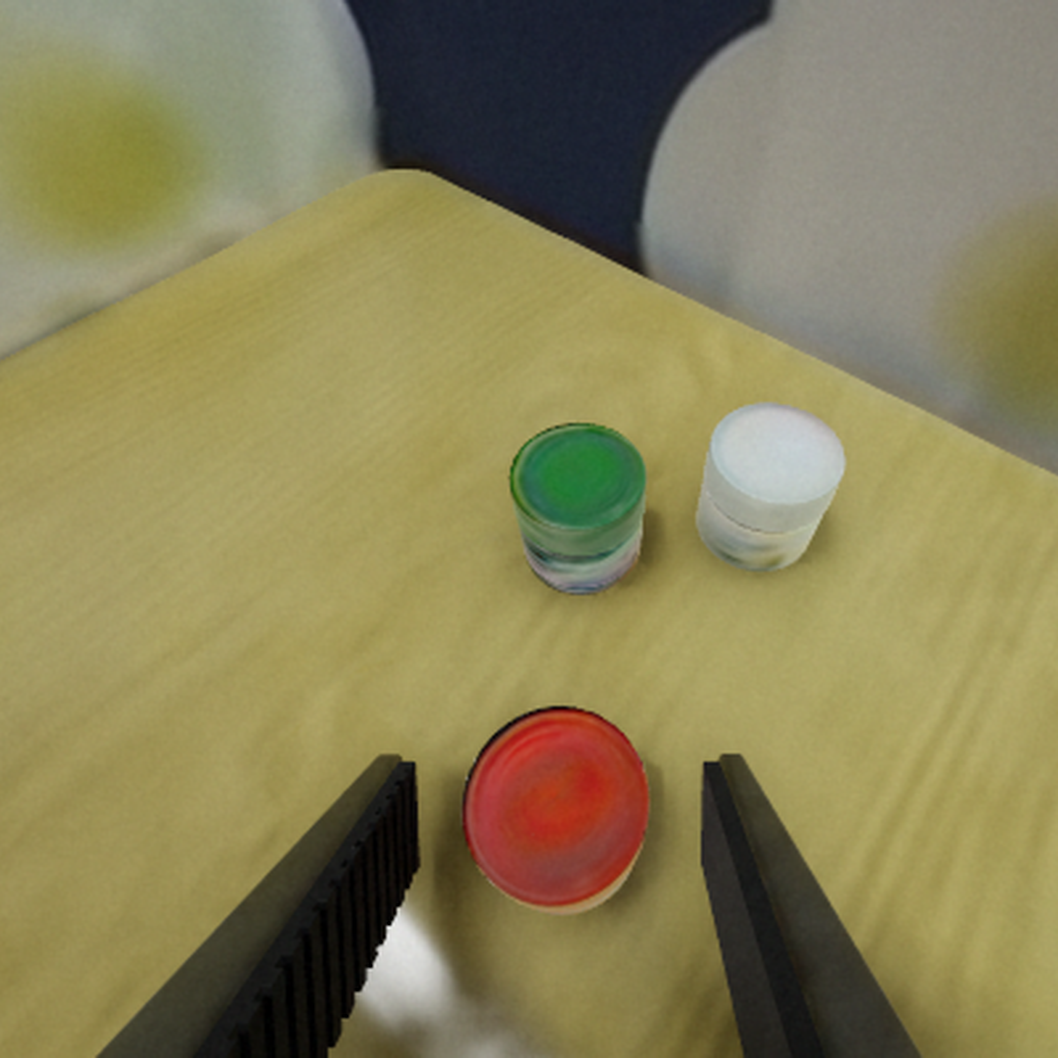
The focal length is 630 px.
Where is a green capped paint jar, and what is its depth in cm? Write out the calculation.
Location: (588, 577)
Edges: (526, 562), (637, 557)
Size in the image = √((637 − 526)² + (562 − 557)²) = 111 px
Actual size ≈ 2.9 cm
Distance = focal length × actual size ÷ size in the image = 630 × 2.9 ÷ 111 = 16.5 cm
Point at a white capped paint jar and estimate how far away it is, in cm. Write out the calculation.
Location: (747, 543)
Edges: (695, 519), (806, 549)
Size in the image = √((806 − 695)² + (549 − 519)²) = 115 px
Actual size ≈ 3.1 cm
Distance = focal length × actual size ÷ size in the image = 630 × 3.1 ÷ 115 = 17.0 cm
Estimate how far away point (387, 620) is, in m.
0.17
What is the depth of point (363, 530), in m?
0.18
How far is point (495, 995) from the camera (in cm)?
12.2
